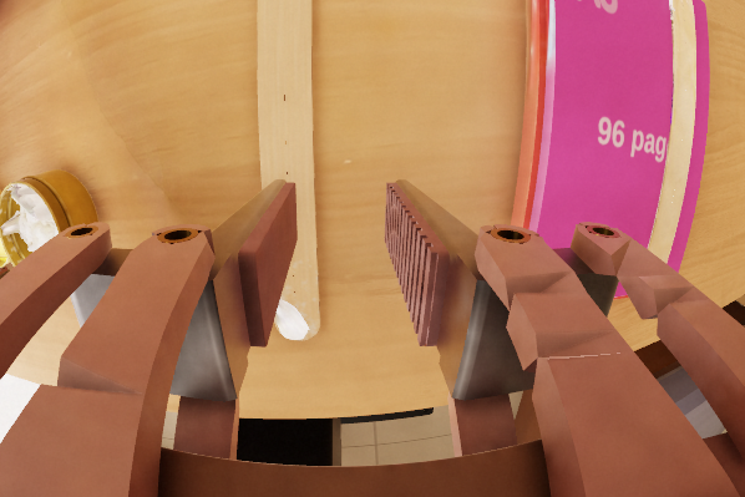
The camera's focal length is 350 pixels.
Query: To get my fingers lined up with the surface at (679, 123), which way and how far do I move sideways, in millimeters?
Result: right by 202mm
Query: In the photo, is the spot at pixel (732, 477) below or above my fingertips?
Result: below
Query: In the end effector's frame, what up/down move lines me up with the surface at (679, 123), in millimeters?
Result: up by 42mm
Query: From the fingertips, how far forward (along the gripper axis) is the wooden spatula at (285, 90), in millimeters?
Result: 59mm
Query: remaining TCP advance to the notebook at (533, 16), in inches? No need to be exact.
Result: 2in
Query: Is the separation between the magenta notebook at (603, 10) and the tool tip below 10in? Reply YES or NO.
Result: YES
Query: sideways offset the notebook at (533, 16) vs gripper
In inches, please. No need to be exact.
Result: right by 4in
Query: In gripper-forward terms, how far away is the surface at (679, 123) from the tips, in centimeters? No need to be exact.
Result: 4cm
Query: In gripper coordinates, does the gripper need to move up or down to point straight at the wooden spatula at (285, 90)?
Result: up
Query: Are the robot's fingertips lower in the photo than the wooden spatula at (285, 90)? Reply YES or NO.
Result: YES
